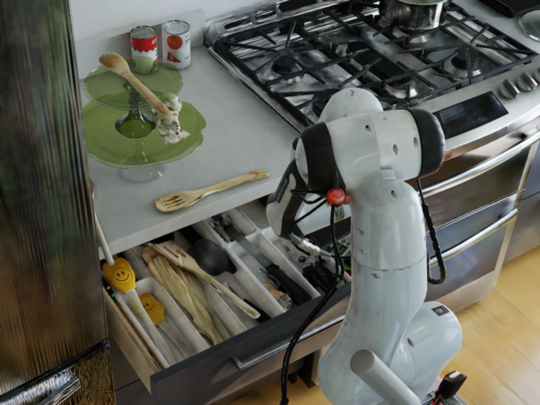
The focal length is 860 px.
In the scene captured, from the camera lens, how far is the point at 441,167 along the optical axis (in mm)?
2317

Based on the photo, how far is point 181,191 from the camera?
1954 mm

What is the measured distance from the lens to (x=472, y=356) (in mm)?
2813

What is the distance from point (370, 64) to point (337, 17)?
273 millimetres

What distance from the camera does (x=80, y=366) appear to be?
166.0 centimetres

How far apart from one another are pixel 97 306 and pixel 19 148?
0.421 meters

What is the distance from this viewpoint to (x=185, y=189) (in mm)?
1976

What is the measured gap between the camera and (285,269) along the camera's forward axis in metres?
1.980

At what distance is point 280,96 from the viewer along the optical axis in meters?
2.209

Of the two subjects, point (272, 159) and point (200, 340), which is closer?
point (200, 340)

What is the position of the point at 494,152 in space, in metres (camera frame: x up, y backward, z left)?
(0.141, -2.432, -0.636)

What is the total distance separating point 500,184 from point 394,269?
145.2cm

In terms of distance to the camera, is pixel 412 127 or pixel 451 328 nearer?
pixel 412 127

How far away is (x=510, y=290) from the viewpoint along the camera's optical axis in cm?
304.2

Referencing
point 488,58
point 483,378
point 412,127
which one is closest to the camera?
point 412,127

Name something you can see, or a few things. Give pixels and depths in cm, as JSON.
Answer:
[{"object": "black utensil", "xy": [213, 254], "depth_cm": 196.1}, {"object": "black kitchen scissors", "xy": [327, 272], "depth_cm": 195.5}, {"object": "black handled knife", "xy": [292, 290], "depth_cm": 191.0}, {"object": "stove grate", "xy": [342, 62], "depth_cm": 238.4}, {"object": "yellow utensil", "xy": [122, 271], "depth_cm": 190.0}]

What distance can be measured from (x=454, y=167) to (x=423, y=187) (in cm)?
17.3

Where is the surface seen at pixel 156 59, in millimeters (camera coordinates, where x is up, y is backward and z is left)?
(389, -2338, 307)
